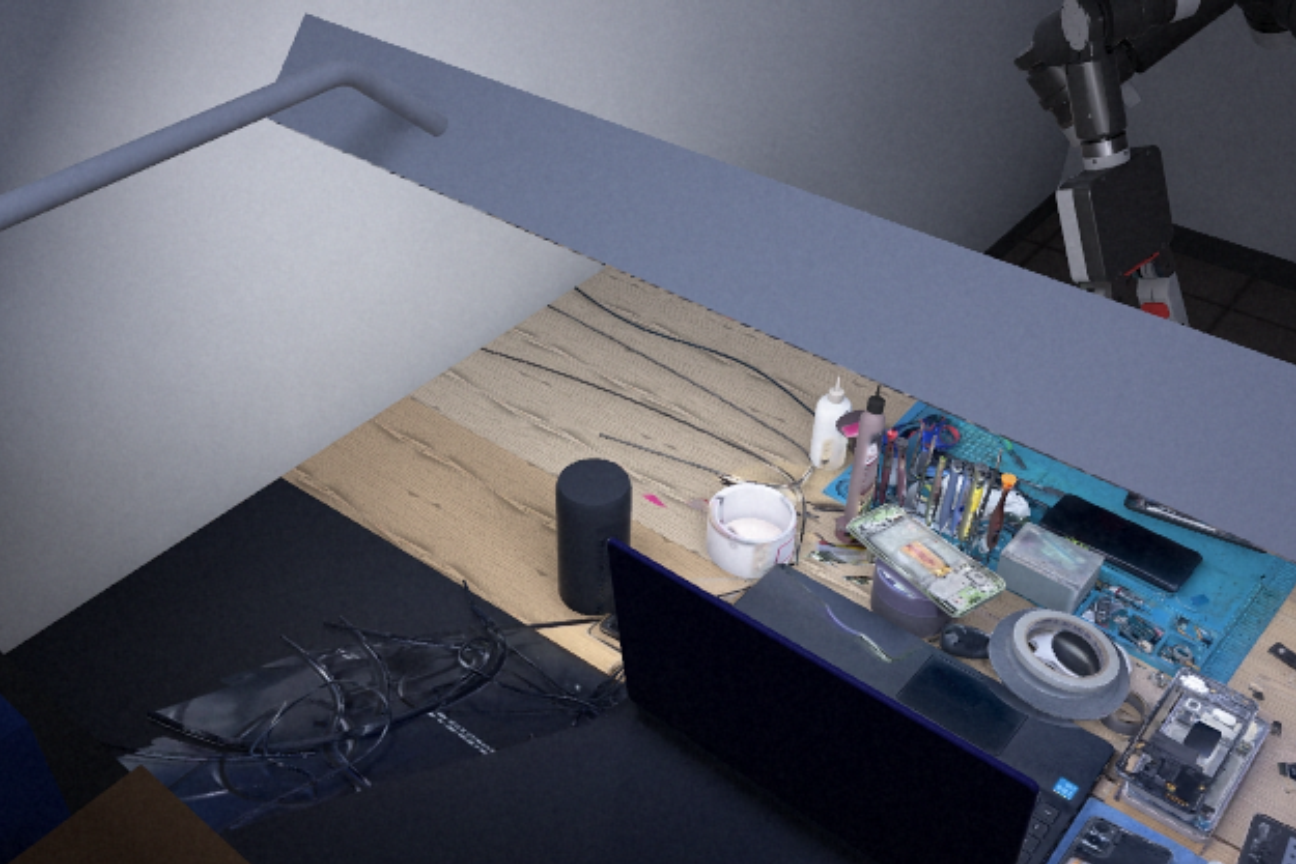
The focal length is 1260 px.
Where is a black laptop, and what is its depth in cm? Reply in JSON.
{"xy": [851, 715], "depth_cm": 96.6}
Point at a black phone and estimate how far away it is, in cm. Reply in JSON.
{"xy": [1172, 558], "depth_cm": 138.6}
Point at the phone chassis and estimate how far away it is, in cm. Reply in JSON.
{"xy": [1162, 778], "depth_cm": 115.9}
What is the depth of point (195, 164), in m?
1.27
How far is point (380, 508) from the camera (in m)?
1.49
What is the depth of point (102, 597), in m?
1.38
